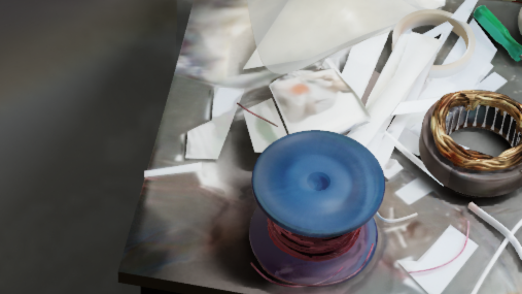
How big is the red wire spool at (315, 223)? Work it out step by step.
Real size: about 17.0 cm
Edge pixels: (313, 287), (320, 129)
Apparent size = sqrt((320 - 313)^2 + (287 - 129)^2) = 158 px
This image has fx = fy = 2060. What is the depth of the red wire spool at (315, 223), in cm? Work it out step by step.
Depth = focal length * real size / apparent size = 2060 * 17.0 / 158 = 221.6 cm
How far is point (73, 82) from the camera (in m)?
2.82
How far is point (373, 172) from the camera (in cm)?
220.2
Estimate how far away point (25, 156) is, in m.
2.97
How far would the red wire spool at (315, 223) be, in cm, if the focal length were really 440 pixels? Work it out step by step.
Depth = focal length * real size / apparent size = 440 * 17.0 / 158 = 47.3 cm
